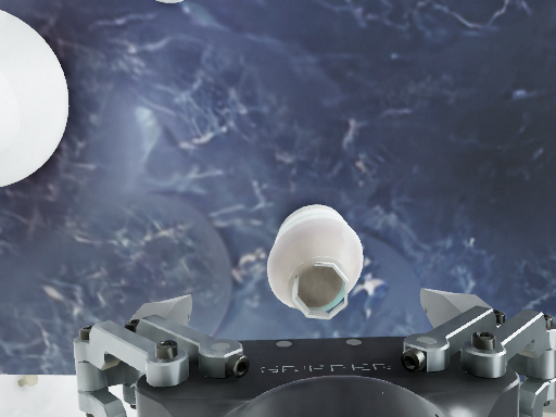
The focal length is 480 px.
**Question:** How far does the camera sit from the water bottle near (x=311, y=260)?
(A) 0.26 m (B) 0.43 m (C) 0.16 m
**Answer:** A

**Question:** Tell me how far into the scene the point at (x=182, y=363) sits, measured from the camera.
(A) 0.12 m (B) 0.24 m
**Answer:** A

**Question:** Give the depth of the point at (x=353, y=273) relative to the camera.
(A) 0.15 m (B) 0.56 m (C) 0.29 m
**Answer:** C

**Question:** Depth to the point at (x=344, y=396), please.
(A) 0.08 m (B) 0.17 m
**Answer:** A

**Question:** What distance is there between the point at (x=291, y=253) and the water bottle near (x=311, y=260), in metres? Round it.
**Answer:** 0.03 m.

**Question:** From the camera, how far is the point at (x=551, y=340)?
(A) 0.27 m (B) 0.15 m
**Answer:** B

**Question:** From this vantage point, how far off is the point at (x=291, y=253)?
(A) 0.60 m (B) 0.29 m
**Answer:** B

